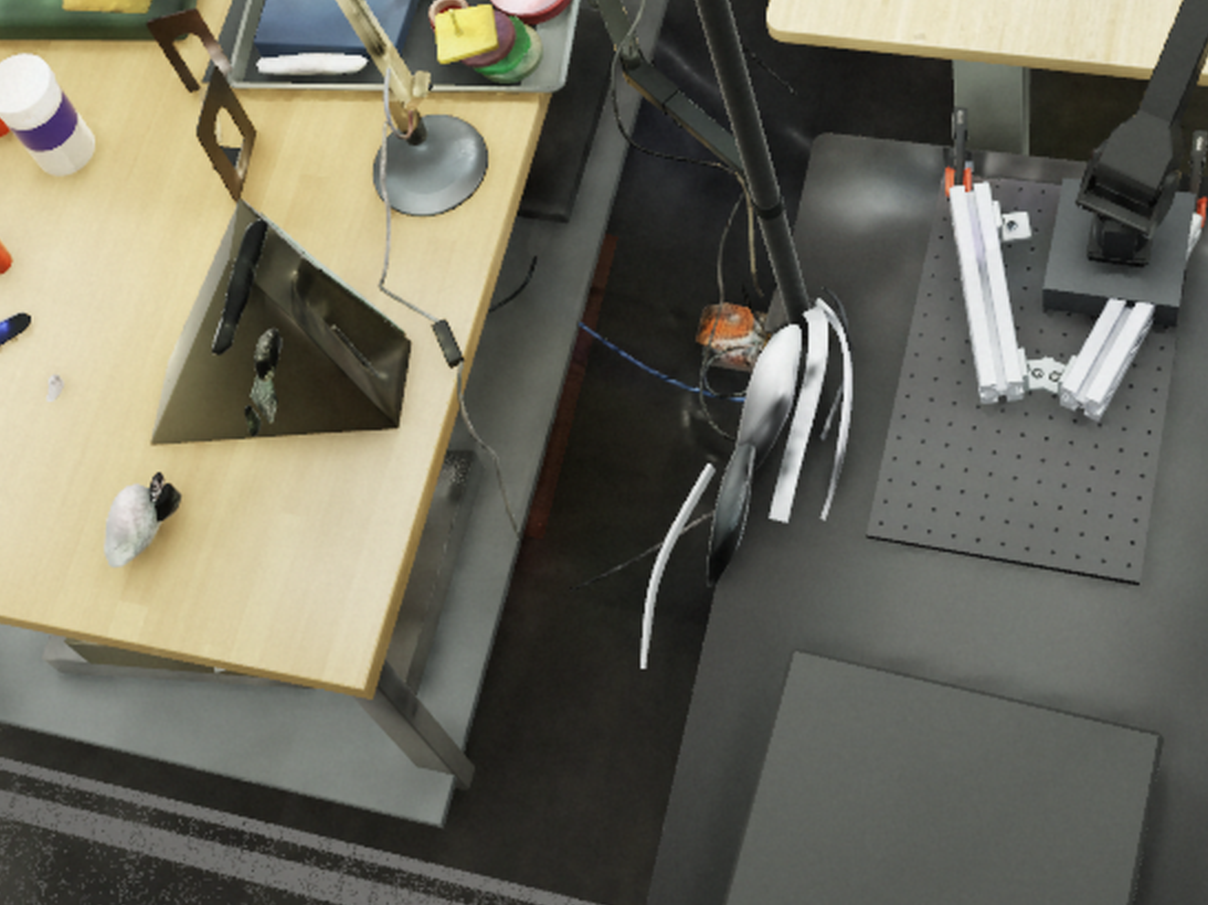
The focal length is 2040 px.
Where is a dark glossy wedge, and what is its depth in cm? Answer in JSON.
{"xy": [274, 312], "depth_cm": 220.5}
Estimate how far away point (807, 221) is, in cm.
235.6
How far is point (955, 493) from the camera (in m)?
2.145
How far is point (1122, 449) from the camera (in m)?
2.128
